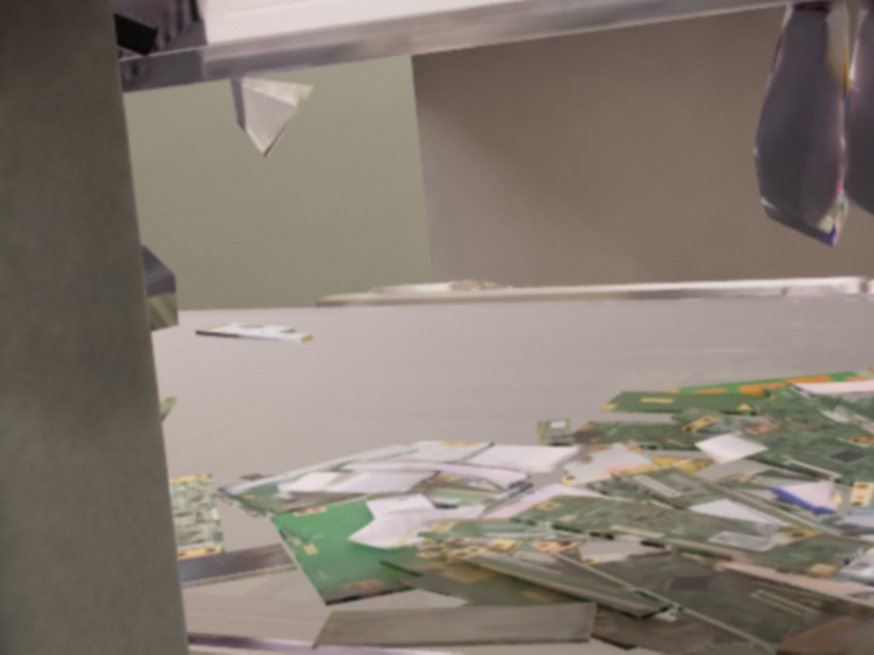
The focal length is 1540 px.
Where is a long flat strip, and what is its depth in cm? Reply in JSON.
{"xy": [576, 627], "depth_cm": 55.9}
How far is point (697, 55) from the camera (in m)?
1.76
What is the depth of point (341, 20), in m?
1.37
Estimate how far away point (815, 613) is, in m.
0.54
